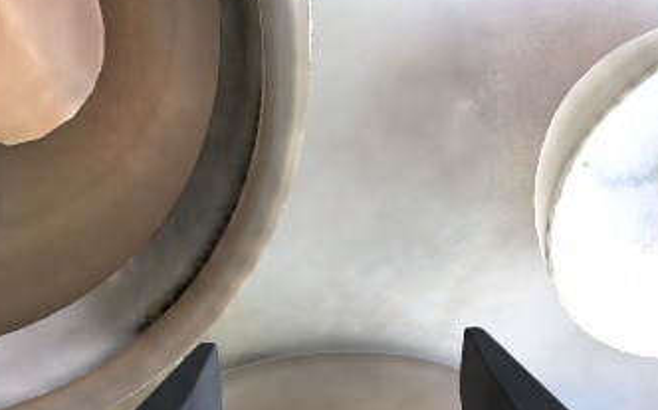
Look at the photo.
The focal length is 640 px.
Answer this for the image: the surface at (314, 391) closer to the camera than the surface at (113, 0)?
No
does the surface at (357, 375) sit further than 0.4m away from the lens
No
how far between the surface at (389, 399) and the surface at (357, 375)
0.018m
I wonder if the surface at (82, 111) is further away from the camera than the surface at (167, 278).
Yes
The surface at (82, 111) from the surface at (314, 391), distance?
0.153m
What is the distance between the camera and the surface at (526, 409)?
0.081m
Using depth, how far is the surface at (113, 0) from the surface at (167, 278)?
0.104m
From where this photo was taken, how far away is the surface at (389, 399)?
0.292m
